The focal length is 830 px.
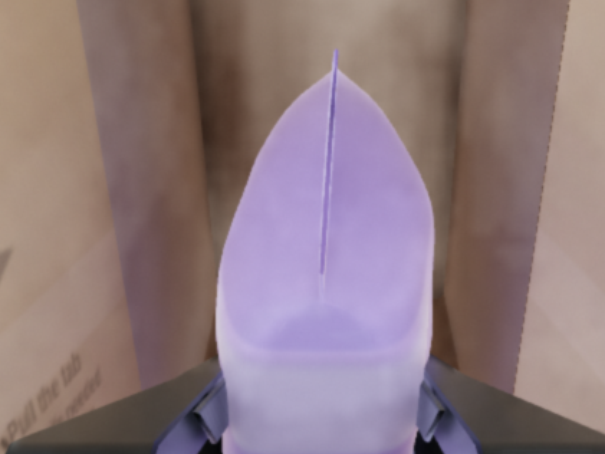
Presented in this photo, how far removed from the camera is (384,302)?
0.133 m

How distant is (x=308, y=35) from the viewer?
0.319 metres

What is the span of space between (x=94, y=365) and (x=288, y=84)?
161 millimetres

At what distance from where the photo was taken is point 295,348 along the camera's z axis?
0.435ft

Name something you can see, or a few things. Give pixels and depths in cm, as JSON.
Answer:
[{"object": "purple white packet", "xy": [344, 392], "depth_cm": 13.8}]

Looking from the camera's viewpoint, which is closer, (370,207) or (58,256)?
(370,207)

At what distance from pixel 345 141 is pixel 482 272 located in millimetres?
123

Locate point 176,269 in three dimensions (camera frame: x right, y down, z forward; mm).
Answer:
(-43, 14, 282)

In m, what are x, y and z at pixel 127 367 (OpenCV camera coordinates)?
(-0.047, 0.037, 0.221)

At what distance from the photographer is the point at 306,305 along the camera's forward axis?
0.411 feet

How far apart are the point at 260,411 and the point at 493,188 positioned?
140 millimetres

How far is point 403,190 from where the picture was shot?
0.164 meters

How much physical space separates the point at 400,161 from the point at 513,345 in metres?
0.078

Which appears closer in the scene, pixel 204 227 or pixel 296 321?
pixel 296 321

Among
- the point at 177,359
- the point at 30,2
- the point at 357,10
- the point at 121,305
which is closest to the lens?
the point at 30,2

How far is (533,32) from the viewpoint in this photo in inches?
8.06

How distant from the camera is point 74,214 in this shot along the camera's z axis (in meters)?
0.187

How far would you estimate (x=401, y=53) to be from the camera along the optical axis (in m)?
0.321
